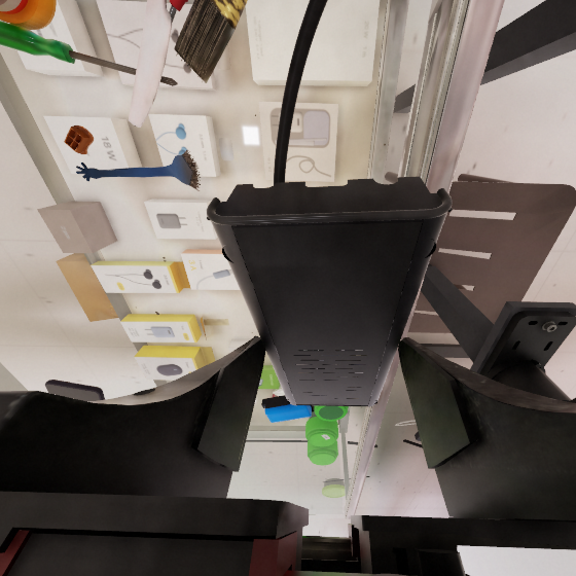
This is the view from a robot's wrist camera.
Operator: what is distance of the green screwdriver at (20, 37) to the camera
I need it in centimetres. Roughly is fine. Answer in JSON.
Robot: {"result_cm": 20}
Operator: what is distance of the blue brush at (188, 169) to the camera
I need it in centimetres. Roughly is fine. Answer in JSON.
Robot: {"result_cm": 23}
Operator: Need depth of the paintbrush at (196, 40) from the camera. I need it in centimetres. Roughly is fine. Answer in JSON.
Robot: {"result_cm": 18}
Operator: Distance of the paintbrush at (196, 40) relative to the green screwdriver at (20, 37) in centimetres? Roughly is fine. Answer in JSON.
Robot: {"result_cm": 12}
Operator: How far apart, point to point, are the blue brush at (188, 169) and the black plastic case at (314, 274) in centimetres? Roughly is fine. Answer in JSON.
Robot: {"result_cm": 19}
